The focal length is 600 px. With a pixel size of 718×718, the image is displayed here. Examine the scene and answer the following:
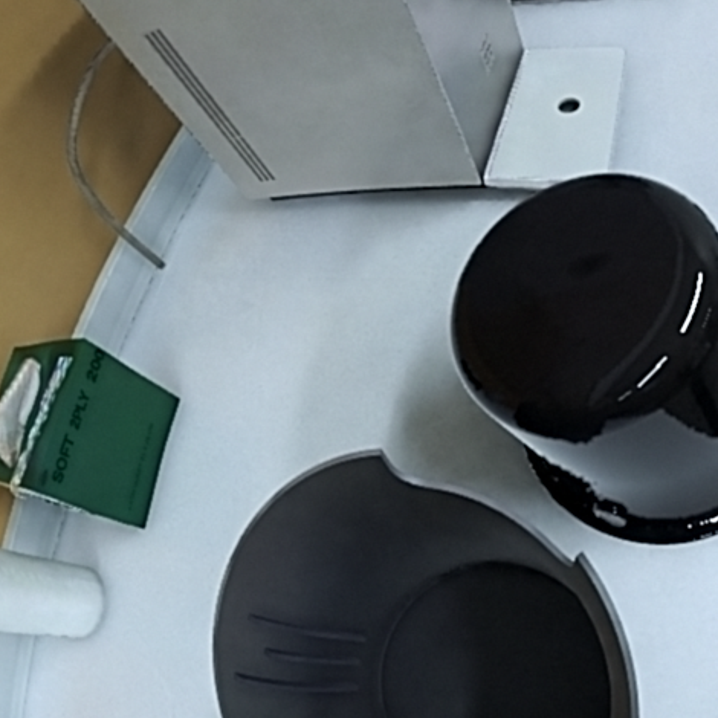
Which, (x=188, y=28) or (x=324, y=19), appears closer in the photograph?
(x=324, y=19)

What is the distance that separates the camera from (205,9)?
1.181 ft

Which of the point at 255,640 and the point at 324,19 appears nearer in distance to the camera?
the point at 255,640

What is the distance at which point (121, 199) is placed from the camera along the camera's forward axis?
60.5 centimetres

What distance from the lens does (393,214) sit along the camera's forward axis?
1.641 ft

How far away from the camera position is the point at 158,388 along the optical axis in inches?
19.15

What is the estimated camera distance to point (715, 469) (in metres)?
0.254

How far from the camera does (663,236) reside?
0.211 metres

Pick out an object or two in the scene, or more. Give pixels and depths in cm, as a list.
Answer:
- black bucket (663, 430): 21.4 cm
- green tissue box (122, 434): 45.5 cm
- silver gray bucket (342, 622): 29.2 cm
- white paper towel roll (28, 587): 39.4 cm
- silver gray drink machine (387, 35): 34.3 cm

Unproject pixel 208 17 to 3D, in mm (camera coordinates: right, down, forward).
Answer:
(-114, -231, 366)

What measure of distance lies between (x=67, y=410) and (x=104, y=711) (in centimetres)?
24.5

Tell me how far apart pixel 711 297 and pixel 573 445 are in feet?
0.263

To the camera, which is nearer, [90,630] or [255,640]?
[255,640]

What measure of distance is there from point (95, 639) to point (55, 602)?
6.1 centimetres

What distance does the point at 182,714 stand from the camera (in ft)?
1.256

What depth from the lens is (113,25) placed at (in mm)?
388

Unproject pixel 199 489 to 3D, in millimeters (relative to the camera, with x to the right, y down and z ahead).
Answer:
(-129, 99, 461)

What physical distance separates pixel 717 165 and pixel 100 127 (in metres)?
0.573
